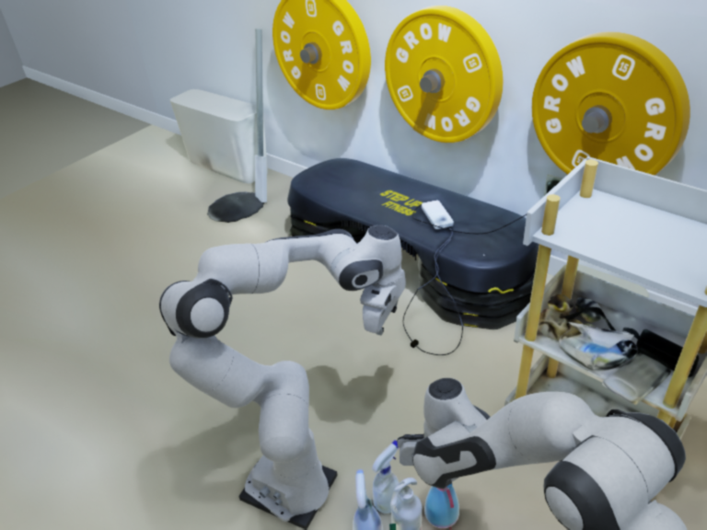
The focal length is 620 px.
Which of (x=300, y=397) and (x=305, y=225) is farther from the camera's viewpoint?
(x=305, y=225)

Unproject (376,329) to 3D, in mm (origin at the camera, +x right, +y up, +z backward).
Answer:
(58, -161, -1536)

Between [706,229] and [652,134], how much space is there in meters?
0.478

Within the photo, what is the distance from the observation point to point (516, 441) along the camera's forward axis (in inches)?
38.85

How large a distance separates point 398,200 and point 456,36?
604 mm

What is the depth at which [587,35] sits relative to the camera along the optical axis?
171.2 centimetres

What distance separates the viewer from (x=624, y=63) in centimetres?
163.9

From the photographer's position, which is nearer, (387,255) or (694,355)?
(694,355)

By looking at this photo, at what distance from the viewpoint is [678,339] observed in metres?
1.485

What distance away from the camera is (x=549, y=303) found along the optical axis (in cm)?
154.8

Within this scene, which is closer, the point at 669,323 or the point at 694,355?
the point at 694,355

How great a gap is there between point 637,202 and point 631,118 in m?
0.423

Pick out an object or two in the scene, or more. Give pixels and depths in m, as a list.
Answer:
- white power bank (437, 216): 2.123 m
- yellow weight plate (437, 34): 1.956 m

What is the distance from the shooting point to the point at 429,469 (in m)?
1.179

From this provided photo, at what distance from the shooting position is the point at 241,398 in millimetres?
1316

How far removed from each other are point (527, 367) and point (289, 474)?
0.647 m

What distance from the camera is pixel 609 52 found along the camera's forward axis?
65.07 inches

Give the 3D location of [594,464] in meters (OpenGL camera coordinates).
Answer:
(0.329, -0.272, -0.845)
